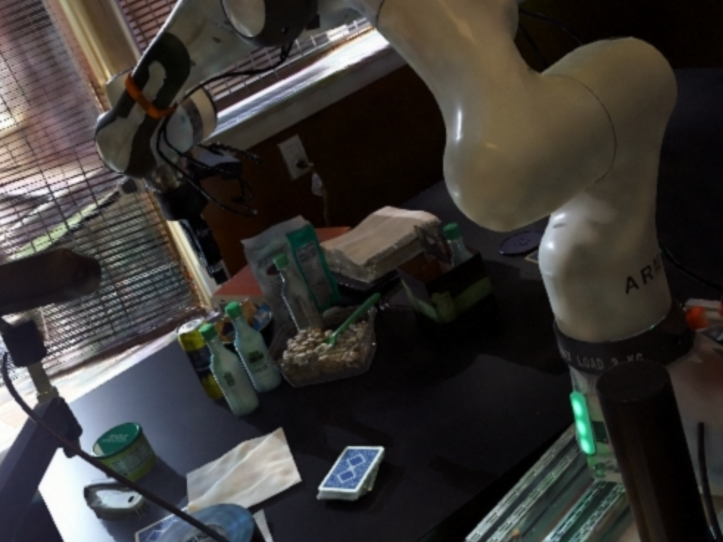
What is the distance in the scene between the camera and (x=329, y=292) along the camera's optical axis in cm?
168.3

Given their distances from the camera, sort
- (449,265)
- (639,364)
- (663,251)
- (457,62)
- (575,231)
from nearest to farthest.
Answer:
(639,364) < (457,62) < (575,231) < (663,251) < (449,265)

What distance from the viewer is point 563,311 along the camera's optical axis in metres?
0.83

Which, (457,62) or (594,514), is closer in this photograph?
(457,62)

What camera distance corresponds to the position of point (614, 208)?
790 mm

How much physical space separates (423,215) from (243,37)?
833 millimetres

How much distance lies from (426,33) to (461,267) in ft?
2.13

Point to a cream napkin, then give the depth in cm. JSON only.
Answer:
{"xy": [240, 470], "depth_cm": 126.7}

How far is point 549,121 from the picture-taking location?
709 mm

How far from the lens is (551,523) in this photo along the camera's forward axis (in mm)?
893

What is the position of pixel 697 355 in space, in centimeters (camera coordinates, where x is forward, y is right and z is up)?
(81.5, 31.6, -8.0)

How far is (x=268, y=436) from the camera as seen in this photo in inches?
52.36

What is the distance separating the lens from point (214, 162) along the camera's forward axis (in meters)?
1.32

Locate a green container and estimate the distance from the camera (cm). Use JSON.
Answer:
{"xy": [105, 447], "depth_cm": 136.8}

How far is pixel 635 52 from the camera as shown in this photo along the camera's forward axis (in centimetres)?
77.7

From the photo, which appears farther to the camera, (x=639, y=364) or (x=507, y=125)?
(x=507, y=125)

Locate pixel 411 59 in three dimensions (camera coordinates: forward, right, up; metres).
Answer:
(0.803, 0.046, 0.196)

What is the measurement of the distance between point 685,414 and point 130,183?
89.0 centimetres

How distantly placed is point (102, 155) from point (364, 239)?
2.095 feet
